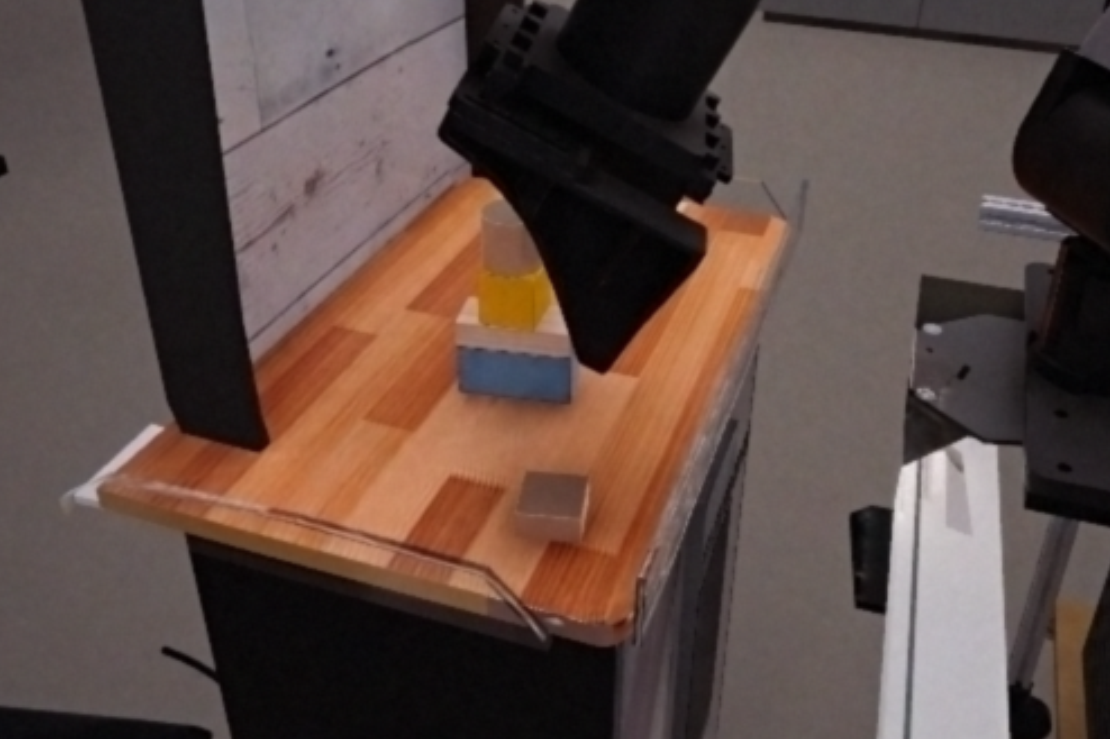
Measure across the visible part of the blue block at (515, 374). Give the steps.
Real size ≈ 6.4 cm
Edges: (456, 372), (579, 377)
Size in the image = √((579 − 456)² + (377 − 372)²) = 123 px
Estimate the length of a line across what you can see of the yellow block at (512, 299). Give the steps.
Real size ≈ 3.7 cm
Edges: (478, 300), (550, 298)
Size in the image = √((550 − 478)² + (300 − 298)²) = 72 px
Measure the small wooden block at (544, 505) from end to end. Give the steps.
Real size ≈ 3.0 cm
Edges: (516, 503), (586, 509)
Size in the image = √((586 − 516)² + (509 − 503)²) = 70 px
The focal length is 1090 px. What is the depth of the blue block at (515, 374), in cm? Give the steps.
Distance from the camera = focal length × real size / size in the image = 1090 × 6.4 / 123 = 56.7 cm
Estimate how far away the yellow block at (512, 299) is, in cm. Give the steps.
Distance from the camera = focal length × real size / size in the image = 1090 × 3.7 / 72 = 56.0 cm
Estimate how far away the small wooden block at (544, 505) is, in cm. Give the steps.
Distance from the camera = focal length × real size / size in the image = 1090 × 3.0 / 70 = 46.7 cm
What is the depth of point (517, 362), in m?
0.559
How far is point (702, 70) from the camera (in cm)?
38.0
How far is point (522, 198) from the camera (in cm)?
37.9
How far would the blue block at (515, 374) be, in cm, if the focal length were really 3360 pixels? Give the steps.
Distance from the camera = focal length × real size / size in the image = 3360 × 6.4 / 123 = 174.8 cm
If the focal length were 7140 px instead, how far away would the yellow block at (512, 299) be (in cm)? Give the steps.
Distance from the camera = focal length × real size / size in the image = 7140 × 3.7 / 72 = 366.9 cm
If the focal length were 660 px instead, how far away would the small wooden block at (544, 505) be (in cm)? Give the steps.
Distance from the camera = focal length × real size / size in the image = 660 × 3.0 / 70 = 28.3 cm
